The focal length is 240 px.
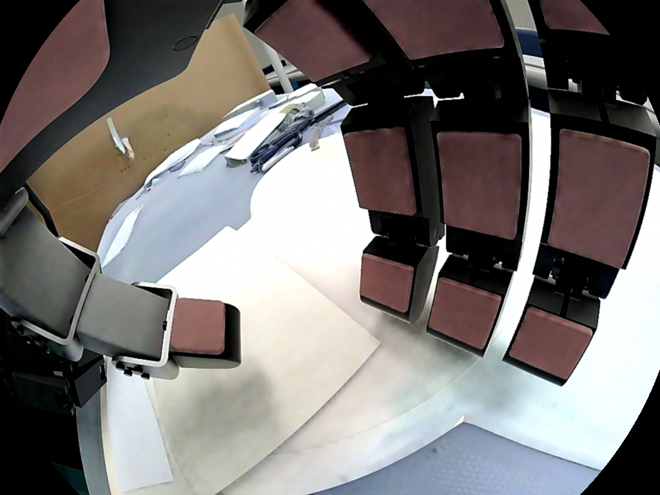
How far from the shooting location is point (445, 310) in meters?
0.077

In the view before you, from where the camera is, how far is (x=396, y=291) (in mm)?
89

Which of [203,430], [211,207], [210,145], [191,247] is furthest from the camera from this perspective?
[210,145]

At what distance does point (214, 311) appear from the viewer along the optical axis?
0.272ft

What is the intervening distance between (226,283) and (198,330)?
85mm

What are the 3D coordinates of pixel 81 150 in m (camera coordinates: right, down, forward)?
(-0.764, -0.298, 0.418)

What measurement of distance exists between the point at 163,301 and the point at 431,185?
113mm

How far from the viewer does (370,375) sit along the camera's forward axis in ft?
0.331

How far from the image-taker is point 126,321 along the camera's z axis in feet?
0.212

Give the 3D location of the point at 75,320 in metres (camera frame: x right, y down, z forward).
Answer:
(-0.088, 0.025, 0.048)

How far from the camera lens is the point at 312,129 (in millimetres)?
328

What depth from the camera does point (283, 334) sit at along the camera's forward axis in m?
0.120

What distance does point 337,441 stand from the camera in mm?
85

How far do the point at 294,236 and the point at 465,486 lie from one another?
186mm

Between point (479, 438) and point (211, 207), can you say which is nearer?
point (479, 438)

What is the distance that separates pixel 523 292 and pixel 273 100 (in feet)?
2.246

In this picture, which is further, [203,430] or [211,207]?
[211,207]
